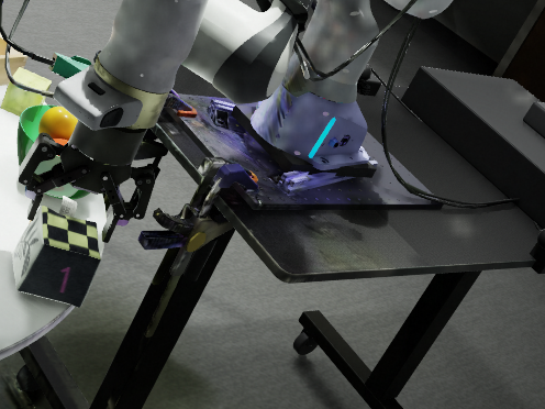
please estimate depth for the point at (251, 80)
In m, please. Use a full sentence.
The point at (251, 80) lies at roughly 1.17 metres from the camera.
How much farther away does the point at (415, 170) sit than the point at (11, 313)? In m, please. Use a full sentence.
Depth-wise, the point at (415, 170) exceeds the point at (11, 313) by 0.80 metres.
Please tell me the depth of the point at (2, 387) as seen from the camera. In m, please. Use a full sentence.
The point at (2, 387) appears at a camera distance of 2.22 metres.
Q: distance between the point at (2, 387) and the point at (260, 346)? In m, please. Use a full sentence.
The real-world distance between the point at (2, 387) and the point at (260, 346) is approximately 0.78 metres.
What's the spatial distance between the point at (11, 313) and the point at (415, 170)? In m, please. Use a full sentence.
distance from the point at (11, 313) to the point at (415, 170) is roughly 1.00 metres
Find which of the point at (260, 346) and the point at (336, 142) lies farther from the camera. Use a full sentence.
Of the two, the point at (260, 346) and the point at (336, 142), the farther is the point at (260, 346).
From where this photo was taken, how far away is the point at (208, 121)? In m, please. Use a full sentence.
Looking through the camera, the point at (208, 121) is about 1.77 metres away.
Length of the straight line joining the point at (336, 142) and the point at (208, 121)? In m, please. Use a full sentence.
distance from the point at (336, 142) to the point at (208, 121) is roughly 0.22 metres
